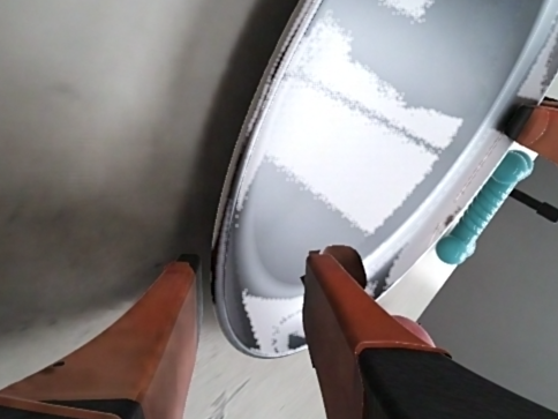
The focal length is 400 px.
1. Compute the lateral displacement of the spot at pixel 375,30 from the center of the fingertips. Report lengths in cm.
right by 4
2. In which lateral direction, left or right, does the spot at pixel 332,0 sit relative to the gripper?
right
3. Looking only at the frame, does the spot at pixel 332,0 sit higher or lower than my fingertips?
higher
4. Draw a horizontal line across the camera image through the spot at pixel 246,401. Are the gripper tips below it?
no
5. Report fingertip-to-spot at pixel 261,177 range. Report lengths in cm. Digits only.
3
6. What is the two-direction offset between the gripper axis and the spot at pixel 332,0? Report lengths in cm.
right by 2; up by 8
